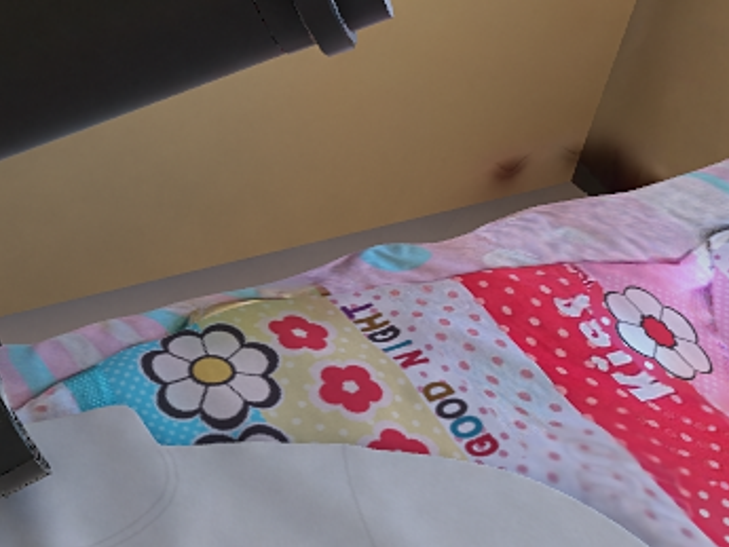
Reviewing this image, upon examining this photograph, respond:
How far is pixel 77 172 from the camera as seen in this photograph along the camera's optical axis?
147.8cm

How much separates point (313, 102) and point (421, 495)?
1028mm

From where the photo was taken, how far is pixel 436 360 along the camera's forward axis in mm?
790

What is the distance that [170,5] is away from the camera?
330mm

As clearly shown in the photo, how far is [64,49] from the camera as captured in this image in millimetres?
334

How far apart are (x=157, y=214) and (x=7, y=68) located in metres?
1.28

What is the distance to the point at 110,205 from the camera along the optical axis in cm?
154.4

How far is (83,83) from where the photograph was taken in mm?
343

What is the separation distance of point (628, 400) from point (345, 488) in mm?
228

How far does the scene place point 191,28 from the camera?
0.34 metres

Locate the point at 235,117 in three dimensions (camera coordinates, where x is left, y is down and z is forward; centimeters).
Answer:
(16.8, -20.4, 157.4)

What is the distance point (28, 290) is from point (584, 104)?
3.138 ft

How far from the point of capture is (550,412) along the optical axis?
0.78 m

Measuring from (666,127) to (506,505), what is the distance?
4.391 ft

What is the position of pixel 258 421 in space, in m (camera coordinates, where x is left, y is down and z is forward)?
(0.062, 0.086, 0.712)

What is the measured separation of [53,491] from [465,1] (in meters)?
1.21

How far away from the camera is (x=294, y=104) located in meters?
1.62

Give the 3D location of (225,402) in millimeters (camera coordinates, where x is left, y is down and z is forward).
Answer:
(82, 76, 715)
